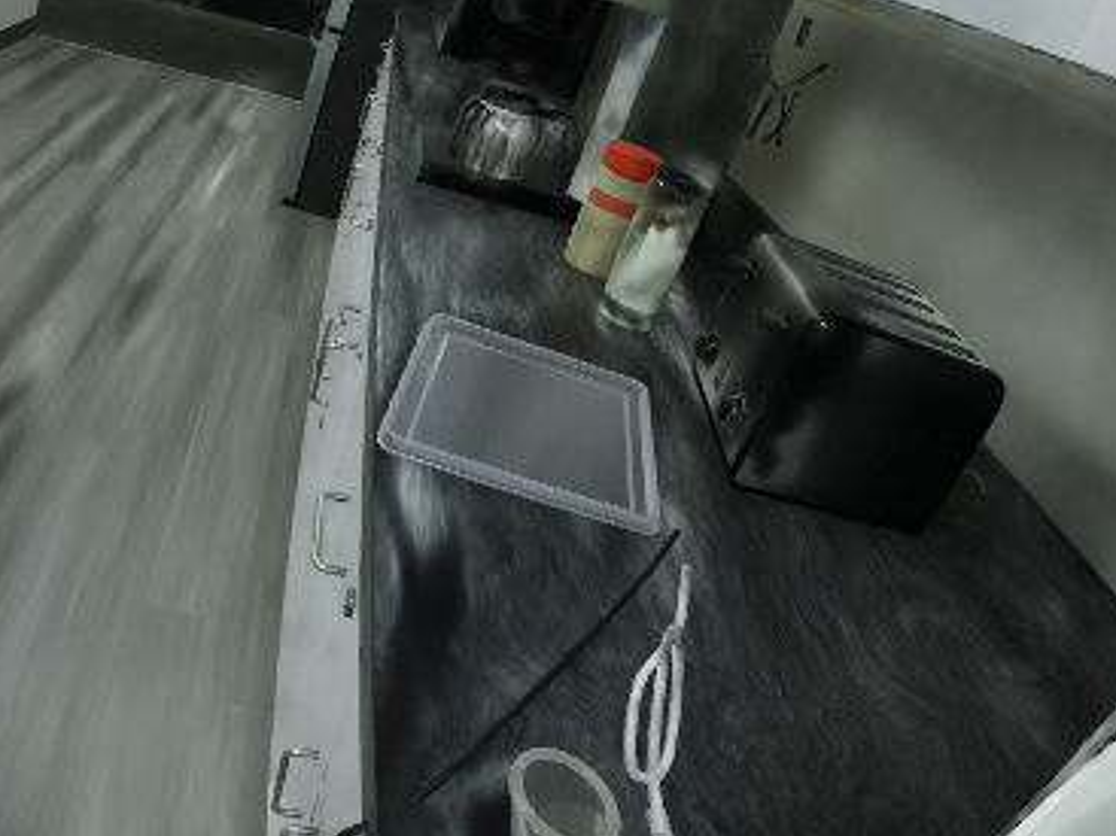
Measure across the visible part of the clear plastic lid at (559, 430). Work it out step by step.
True size ≈ 23.6 cm
Opposite edges: (401, 378), (653, 462)
Apparent size = √((653 − 401)² + (462 − 378)²) = 266 px
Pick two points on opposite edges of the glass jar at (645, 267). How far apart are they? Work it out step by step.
True size ≈ 19.8 cm
Opposite edges: (621, 324), (687, 170)
Apparent size = √((687 − 621)² + (324 − 170)²) = 168 px
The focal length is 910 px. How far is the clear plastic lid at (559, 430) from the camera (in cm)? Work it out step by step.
Distance from the camera = focal length × true size ÷ apparent size = 910 × 23.6 ÷ 266 = 80.7 cm
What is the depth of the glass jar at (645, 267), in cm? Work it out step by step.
Distance from the camera = focal length × true size ÷ apparent size = 910 × 19.8 ÷ 168 = 107.2 cm
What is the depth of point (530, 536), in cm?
66.4
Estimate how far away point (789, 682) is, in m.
0.613
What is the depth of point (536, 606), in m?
0.596
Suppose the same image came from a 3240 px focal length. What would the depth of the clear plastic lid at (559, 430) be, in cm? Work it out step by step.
Distance from the camera = focal length × true size ÷ apparent size = 3240 × 23.6 ÷ 266 = 287.5 cm
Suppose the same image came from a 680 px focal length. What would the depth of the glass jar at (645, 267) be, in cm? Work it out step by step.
Distance from the camera = focal length × true size ÷ apparent size = 680 × 19.8 ÷ 168 = 80.1 cm
